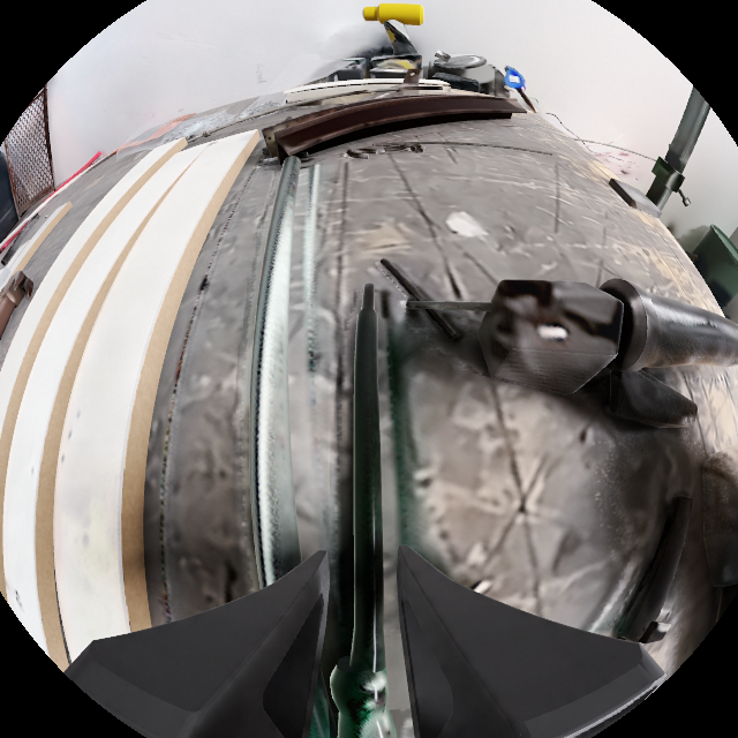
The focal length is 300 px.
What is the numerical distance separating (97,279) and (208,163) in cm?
16.4

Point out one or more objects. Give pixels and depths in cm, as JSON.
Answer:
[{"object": "rusty angle iron", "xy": [294, 138], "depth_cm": 20.3}, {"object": "long green screwdriver", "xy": [369, 684], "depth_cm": 5.5}]

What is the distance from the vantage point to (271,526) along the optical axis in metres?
0.083

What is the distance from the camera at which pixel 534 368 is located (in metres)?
0.107

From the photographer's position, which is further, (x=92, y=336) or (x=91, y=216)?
(x=91, y=216)

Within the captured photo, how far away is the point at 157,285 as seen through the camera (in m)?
0.138

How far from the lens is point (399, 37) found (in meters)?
0.332

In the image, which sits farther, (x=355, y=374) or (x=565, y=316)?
(x=355, y=374)

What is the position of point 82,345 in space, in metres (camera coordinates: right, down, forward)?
(-0.190, -0.016, 0.131)

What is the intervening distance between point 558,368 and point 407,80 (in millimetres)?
493

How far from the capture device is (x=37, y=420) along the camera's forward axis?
0.327ft

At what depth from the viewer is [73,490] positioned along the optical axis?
0.084 metres

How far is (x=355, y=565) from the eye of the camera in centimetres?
8.2

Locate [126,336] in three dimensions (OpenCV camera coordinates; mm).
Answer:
(-131, -18, 123)

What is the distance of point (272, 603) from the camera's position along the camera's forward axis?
1.59 inches

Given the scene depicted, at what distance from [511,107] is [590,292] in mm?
441

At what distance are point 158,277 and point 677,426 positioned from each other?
1.024ft

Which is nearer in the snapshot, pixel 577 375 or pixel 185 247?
pixel 577 375
